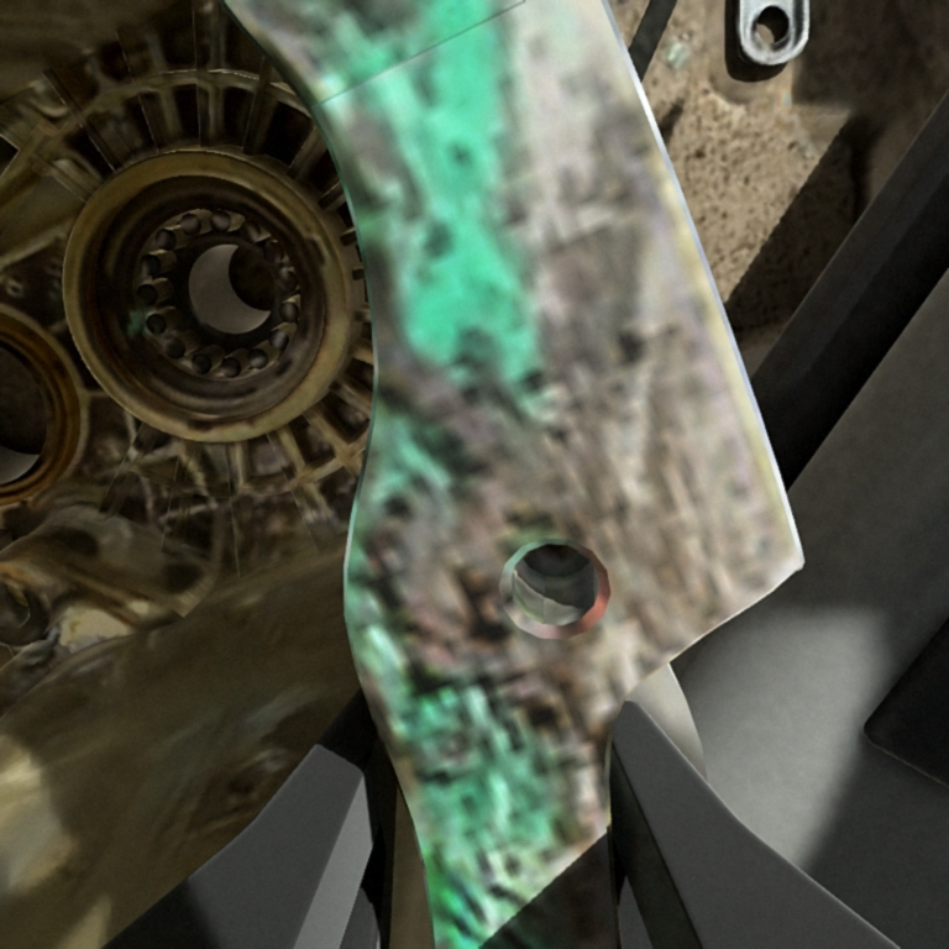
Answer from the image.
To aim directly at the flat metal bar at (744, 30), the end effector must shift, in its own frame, up.
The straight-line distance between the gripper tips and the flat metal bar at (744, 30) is 16 in.
